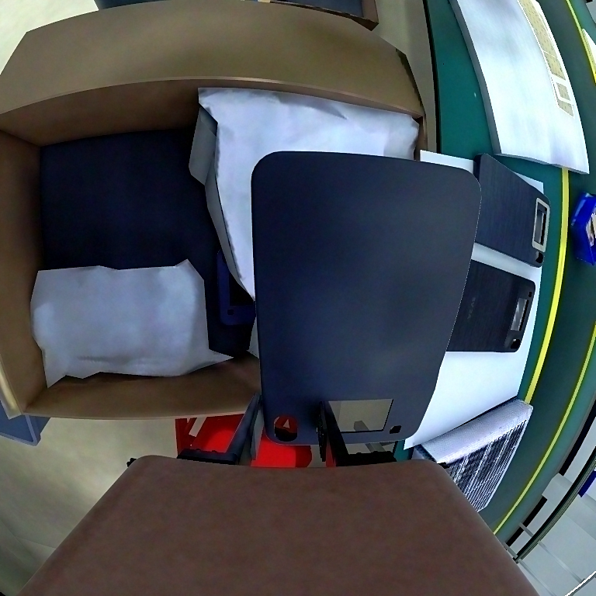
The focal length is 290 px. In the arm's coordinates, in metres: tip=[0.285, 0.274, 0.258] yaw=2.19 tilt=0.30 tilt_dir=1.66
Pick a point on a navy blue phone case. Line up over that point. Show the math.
Navy blue phone case: at (498, 210)
Spot straight below the gripper: (250, 312)
Offset right in the picture: about 0.303 m
Offset up in the picture: about 0.166 m
Picture right, in the arm's axes = (cos(yaw), sin(yaw)) = (cos(2.19), sin(2.19)) = (-0.580, 0.814)
Picture up, in the arm's axes = (-sin(yaw), cos(yaw)) = (-0.814, -0.580)
Move = offset right * picture right + offset up * picture up = 0.303 * (-0.580, 0.814) + 0.166 * (-0.814, -0.580) = (-0.311, 0.150) m
Goal = tip + move = (0.285, 0.274) + (-0.311, 0.150) = (-0.026, 0.424) m
Distance to move = sqrt((-0.311)^2 + 0.150^2) = 0.345 m
Already lined up (within 0.02 m)? 0.345 >= 0.02, so no
